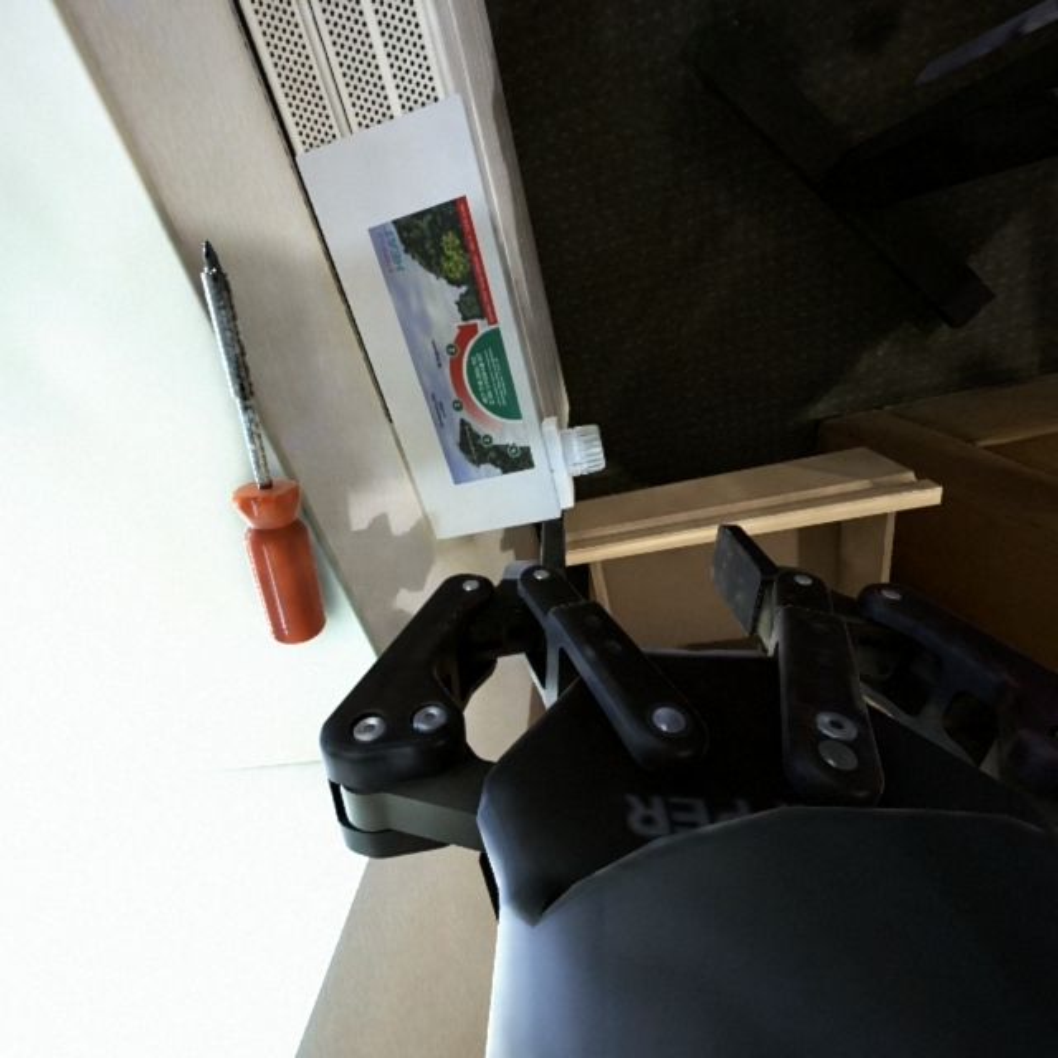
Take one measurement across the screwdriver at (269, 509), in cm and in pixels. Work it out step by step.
Real span ≈ 17.3 cm
Edge pixels: (204, 272), (306, 641)
Apparent span = √((306 - 204)² + (641 - 272)²) = 383 px
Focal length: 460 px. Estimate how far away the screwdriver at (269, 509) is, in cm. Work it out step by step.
Distance from the camera = focal length · real span / apparent span = 460 · 17.3 / 383 = 20.8 cm
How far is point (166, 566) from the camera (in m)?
0.270
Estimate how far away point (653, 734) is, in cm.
6.9
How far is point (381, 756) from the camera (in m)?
0.073
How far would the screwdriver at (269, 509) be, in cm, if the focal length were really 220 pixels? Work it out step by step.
Distance from the camera = focal length · real span / apparent span = 220 · 17.3 / 383 = 9.9 cm
